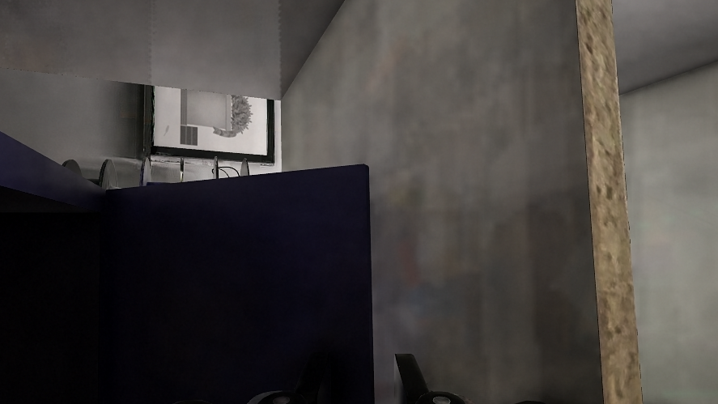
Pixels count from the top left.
> How much is the distance from the point at (487, 104) to the point at (460, 194), in millimeters?
27 mm
> Depth reading at the point at (487, 104), in millimeters?
111 mm
> How far is the point at (273, 146) from me, looking through this camera, in millimeters?
1160 mm
> hey which is further back, the point at (669, 53) or the point at (555, 149)
The point at (669, 53)
> What depth does the camera see the point at (528, 101) at, in millimeters?
97 mm
> What depth would a depth sensor at the camera report for the point at (516, 6), in millimeters?
102 mm
